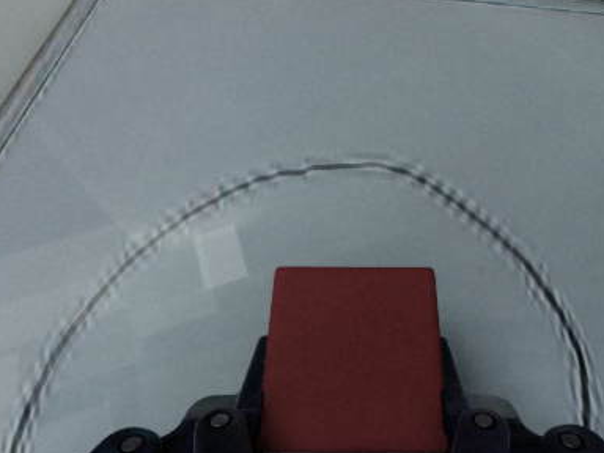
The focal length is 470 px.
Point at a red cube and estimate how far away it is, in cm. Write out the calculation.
Position in the image: (356, 397)
Opposite edges: (264, 362), (441, 362)
Size in pixels = 441 - 264 = 177 px
Actual size ~ 4.9 cm
Distance = focal length * actual size / size in pixels = 470 * 4.9 / 177 = 13.0 cm
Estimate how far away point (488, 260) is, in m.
0.209
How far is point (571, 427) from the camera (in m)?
0.111
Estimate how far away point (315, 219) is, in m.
0.217
